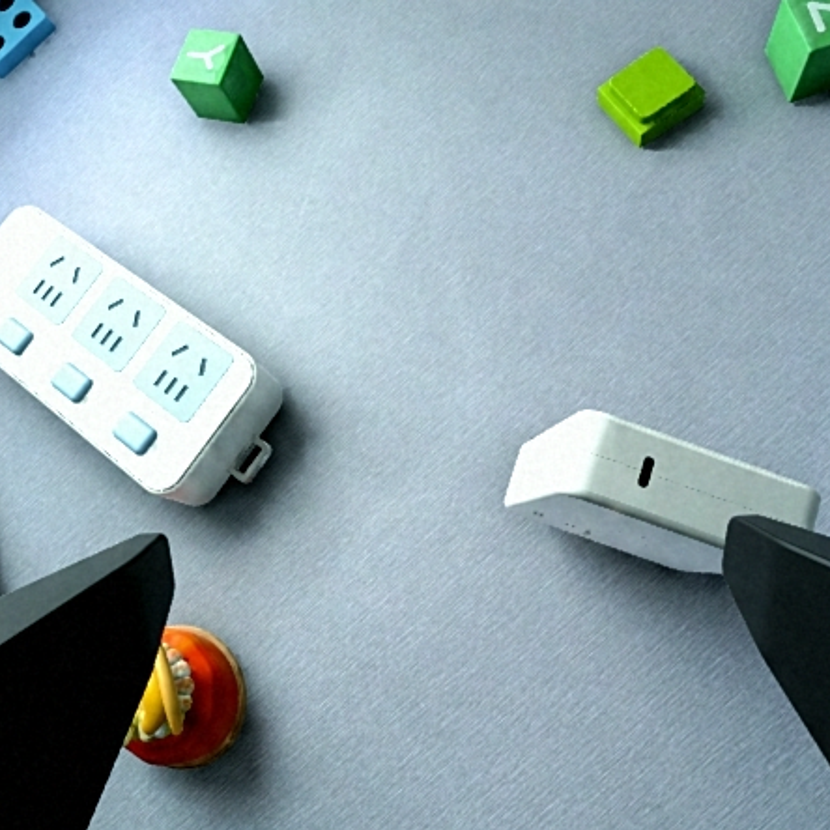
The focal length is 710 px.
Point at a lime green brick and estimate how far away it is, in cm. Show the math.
Position in the image: (660, 98)
Opposite edges: (629, 65), (672, 126)
Span in the image = sqrt((672 - 629)**2 + (126 - 65)**2) = 75 px
True span ~ 3.2 cm
Depth = focal length * true span / span in the image = 710 * 3.2 / 75 = 30.3 cm
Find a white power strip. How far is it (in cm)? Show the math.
Position in the image: (180, 434)
Opposite edges: (65, 420), (160, 293)
Span in the image = sqrt((160 - 65)**2 + (420 - 293)**2) = 159 px
True span ~ 6.9 cm
Depth = focal length * true span / span in the image = 710 * 6.9 / 159 = 30.8 cm
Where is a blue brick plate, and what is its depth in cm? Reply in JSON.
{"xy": [21, 30], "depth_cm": 40.8}
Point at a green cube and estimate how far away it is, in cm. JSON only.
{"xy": [802, 36], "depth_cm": 27.5}
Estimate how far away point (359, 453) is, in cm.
30.6
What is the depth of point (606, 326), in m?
0.29
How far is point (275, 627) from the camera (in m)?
0.29
